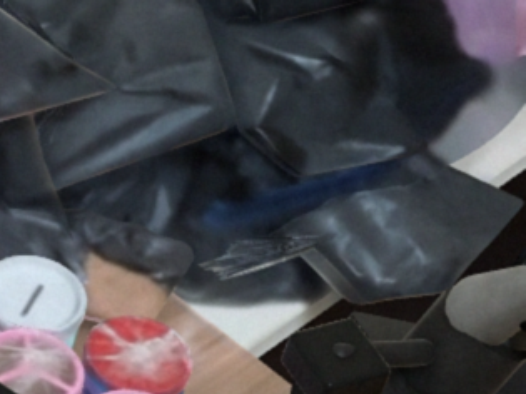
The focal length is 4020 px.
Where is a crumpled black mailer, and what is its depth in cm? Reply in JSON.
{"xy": [316, 97], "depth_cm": 242.8}
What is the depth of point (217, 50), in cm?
241.1
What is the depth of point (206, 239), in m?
2.432
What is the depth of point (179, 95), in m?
2.380
